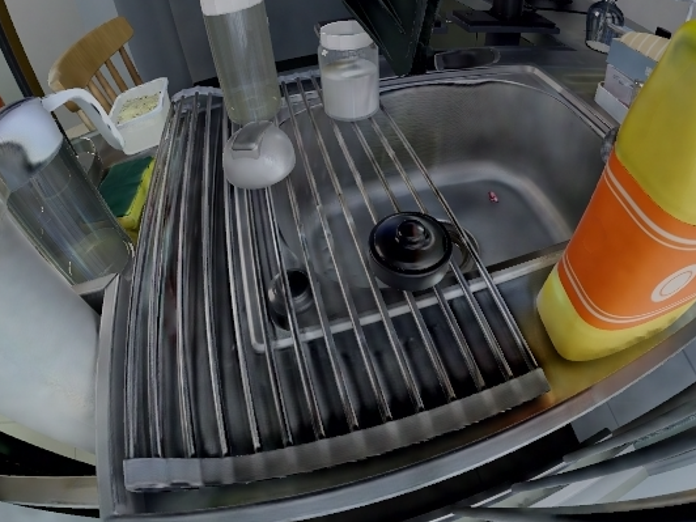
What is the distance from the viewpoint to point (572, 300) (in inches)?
7.71

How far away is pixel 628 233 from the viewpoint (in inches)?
5.54

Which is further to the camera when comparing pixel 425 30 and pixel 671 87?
pixel 425 30

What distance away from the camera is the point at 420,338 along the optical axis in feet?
0.815

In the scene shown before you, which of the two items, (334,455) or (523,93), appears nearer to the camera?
(334,455)

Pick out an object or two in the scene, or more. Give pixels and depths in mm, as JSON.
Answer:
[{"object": "wooden chair", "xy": [87, 55], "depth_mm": 525}, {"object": "yellow dish soap jug", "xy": [619, 272], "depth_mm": 154}]

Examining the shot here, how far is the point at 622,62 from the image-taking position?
361 millimetres

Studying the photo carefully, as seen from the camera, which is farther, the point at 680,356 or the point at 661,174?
the point at 680,356

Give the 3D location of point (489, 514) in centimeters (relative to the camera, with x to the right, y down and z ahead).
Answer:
(15.2, 28.0, 32.6)

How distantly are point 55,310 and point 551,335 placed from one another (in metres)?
0.320

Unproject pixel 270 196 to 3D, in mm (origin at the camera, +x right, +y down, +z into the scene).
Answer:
(-70, -57, 327)

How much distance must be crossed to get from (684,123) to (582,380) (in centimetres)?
18.5

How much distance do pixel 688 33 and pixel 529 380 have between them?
0.682ft

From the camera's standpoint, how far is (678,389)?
482 mm

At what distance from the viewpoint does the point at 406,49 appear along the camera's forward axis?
239mm

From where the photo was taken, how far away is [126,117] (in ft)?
1.346

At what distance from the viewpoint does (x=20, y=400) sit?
0.154 m

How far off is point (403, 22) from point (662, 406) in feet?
2.128
